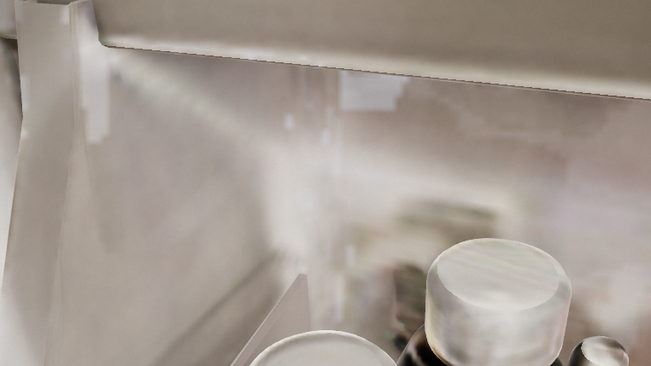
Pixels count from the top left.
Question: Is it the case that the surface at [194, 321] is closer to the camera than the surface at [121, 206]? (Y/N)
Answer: N

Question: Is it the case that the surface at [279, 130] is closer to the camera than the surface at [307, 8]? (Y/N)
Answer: N

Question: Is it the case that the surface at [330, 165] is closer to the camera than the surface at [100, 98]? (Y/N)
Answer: N

